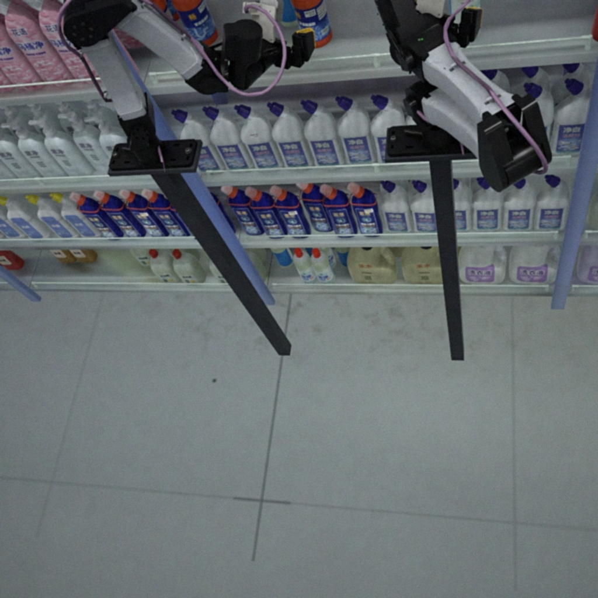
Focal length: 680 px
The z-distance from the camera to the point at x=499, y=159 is 1.0 meters.
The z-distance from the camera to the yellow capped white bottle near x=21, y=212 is 2.3 meters.
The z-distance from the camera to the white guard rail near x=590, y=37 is 1.3 meters.
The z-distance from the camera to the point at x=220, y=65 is 1.4 meters.
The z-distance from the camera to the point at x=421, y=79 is 1.2 meters.
